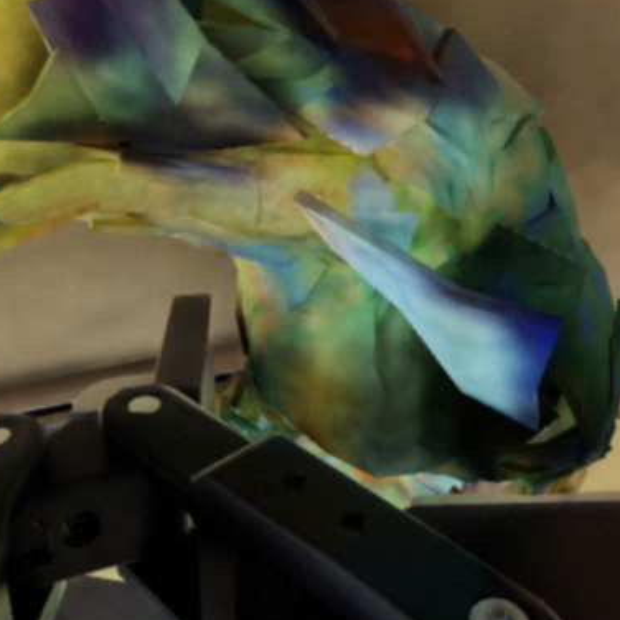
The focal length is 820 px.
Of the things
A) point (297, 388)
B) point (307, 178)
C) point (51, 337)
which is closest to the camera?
point (307, 178)

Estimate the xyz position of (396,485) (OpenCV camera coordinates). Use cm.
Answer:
(1.6, 3.2, 15.4)

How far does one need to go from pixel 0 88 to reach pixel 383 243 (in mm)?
42

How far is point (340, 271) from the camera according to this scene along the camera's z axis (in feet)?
0.373

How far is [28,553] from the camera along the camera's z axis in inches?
4.43

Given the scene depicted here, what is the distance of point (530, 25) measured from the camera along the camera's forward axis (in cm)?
13.5

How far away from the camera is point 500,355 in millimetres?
78

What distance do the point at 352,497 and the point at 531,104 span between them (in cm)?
5.4

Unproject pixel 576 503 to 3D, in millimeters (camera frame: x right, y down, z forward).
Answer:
(32, 23, 100)

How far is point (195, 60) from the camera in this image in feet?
0.269

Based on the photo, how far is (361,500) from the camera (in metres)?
0.088

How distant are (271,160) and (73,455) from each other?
4.9 cm

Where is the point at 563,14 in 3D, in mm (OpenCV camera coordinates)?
(42, -49, 134)

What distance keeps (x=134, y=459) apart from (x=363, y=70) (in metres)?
0.056

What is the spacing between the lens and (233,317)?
20.6 centimetres

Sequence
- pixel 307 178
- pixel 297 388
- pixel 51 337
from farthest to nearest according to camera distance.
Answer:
pixel 51 337 > pixel 297 388 > pixel 307 178

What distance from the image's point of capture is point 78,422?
0.389 ft

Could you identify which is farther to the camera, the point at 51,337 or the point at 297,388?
the point at 51,337

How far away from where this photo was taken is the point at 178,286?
191mm

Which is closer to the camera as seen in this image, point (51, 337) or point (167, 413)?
point (167, 413)

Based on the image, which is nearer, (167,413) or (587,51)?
(167,413)

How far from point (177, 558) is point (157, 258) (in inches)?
3.10

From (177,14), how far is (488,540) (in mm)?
66
